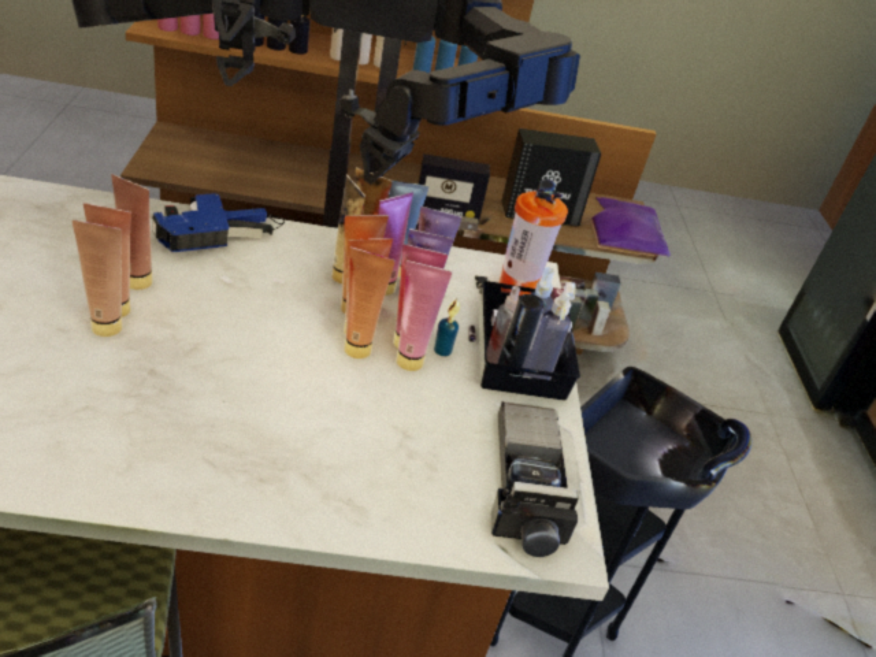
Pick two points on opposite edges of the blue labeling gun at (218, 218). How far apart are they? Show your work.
Real size ≈ 23.0 cm
Edges: (151, 227), (269, 213)
Size in the image = √((269 − 151)² + (227 − 213)²) = 119 px
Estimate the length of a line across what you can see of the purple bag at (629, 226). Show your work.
Real size ≈ 24.8 cm
Edges: (591, 220), (662, 232)
Size in the image = √((662 − 591)² + (232 − 220)²) = 72 px
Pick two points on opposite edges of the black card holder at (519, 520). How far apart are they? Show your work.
Real size ≈ 11.4 cm
Edges: (491, 513), (570, 538)
Size in the image = √((570 − 491)² + (538 − 513)²) = 83 px
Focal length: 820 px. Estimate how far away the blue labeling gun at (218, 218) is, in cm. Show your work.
Distance from the camera = focal length × real size ÷ size in the image = 820 × 23.0 ÷ 119 = 158.5 cm
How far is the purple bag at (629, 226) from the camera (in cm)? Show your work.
Distance from the camera = focal length × real size ÷ size in the image = 820 × 24.8 ÷ 72 = 282.4 cm
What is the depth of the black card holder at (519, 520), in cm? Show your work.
Distance from the camera = focal length × real size ÷ size in the image = 820 × 11.4 ÷ 83 = 112.6 cm
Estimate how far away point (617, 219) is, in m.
2.808
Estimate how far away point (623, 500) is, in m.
1.614
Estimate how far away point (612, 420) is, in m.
1.806
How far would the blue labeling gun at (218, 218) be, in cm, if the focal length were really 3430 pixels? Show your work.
Distance from the camera = focal length × real size ÷ size in the image = 3430 × 23.0 ÷ 119 = 662.9 cm
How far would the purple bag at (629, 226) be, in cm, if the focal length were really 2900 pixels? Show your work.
Distance from the camera = focal length × real size ÷ size in the image = 2900 × 24.8 ÷ 72 = 998.9 cm
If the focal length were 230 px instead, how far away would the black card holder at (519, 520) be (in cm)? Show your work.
Distance from the camera = focal length × real size ÷ size in the image = 230 × 11.4 ÷ 83 = 31.6 cm
